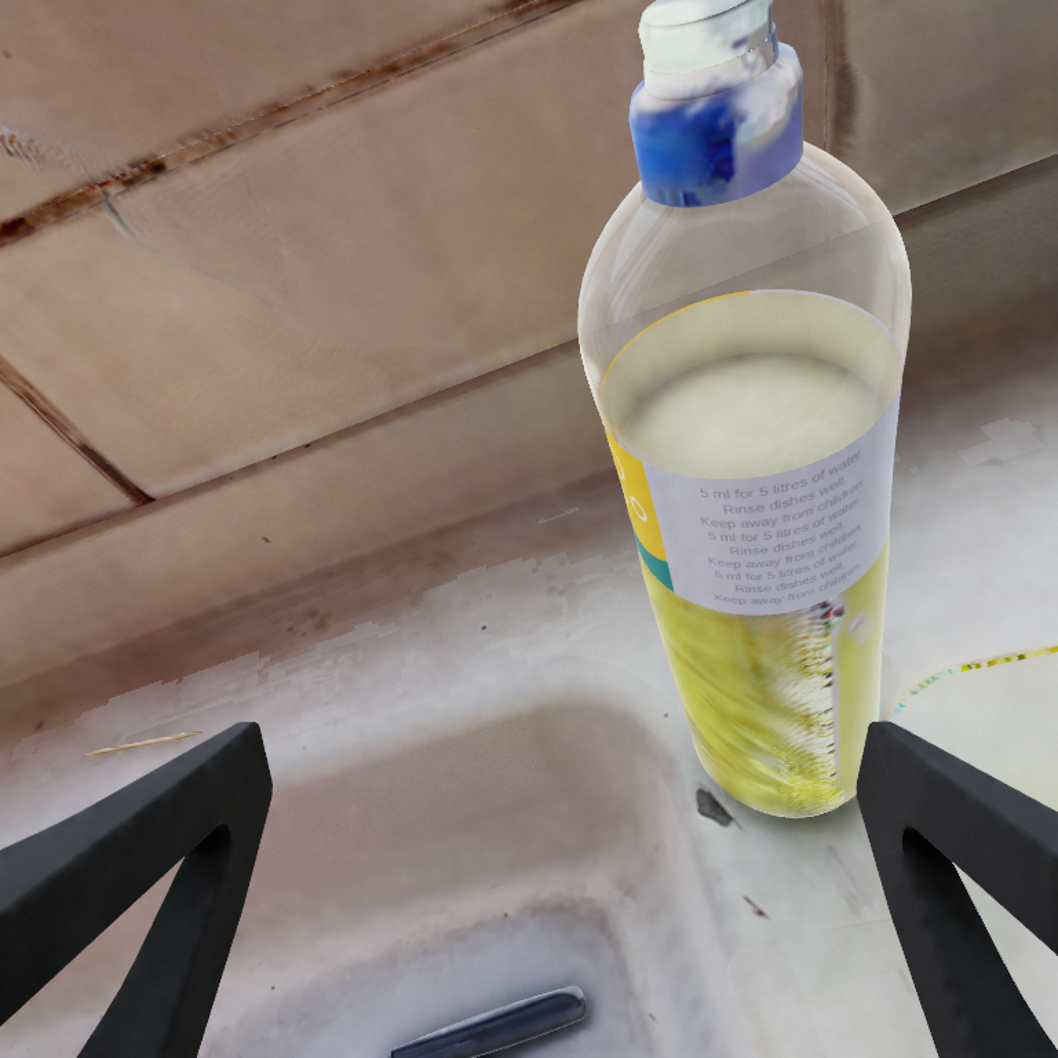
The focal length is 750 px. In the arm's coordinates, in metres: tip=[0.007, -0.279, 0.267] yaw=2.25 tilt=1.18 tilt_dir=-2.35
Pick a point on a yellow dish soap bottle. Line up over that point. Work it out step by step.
Yellow dish soap bottle: at (802, 386)
Spot straight below the gripper: (719, 1009)
Gap right in the image ~ 0.046 m
Gap up in the image ~ 0.049 m
Image right, in the arm's axes = (cos(yaw), sin(yaw)) = (cos(2.25), sin(2.25)) = (-0.628, 0.778)
Image up, in the arm's axes = (-sin(yaw), cos(yaw)) = (-0.778, -0.628)
Move = gap right * image right + gap up * image up = 0.046 * (-0.628, 0.778) + 0.049 * (-0.778, -0.628) = (-0.067, 0.005) m
Target = tip + move = (0.007, -0.279) + (-0.067, 0.005) = (-0.060, -0.274) m
Length of the move = sqrt((-0.067)**2 + 0.005**2) = 0.067 m
Lined up before moving (within 0.02 m)? 0.067 >= 0.02, so no
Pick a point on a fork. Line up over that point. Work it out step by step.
Fork: at (533, 1022)
Spot straight below the gripper: (719, 1009)
Gap right in the image ~ -0.079 m
Gap up in the image ~ 0.002 m
Image right, in the arm's axes = (cos(yaw), sin(yaw)) = (cos(2.25), sin(2.25)) = (-0.628, 0.778)
Image up, in the arm's axes = (-sin(yaw), cos(yaw)) = (-0.778, -0.628)
Move = gap right * image right + gap up * image up = -0.079 * (-0.628, 0.778) + 0.002 * (-0.778, -0.628) = (0.048, -0.063) m
Target = tip + move = (0.007, -0.279) + (0.048, -0.063) = (0.055, -0.342) m
Length of the move = sqrt(0.048**2 + (-0.063)**2) = 0.079 m
Lined up before moving (within 0.02 m)? 0.079 >= 0.02, so no
